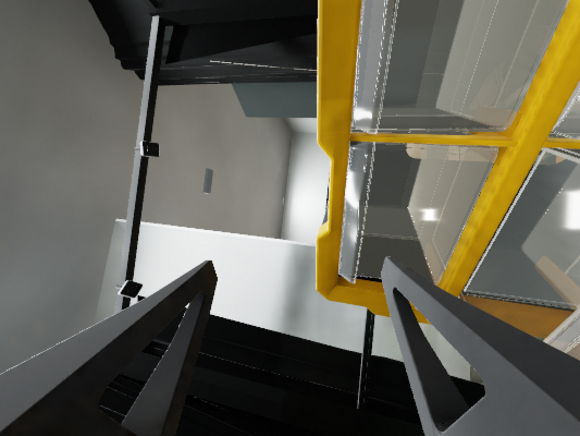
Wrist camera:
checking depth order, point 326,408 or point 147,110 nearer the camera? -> point 326,408
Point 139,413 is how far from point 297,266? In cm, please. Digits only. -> 156.7
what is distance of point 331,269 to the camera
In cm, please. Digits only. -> 16.5
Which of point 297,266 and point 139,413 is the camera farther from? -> point 297,266
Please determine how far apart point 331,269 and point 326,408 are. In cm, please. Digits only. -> 115.1
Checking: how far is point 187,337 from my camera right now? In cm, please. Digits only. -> 9.1
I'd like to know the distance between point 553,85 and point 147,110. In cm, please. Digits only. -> 159.8
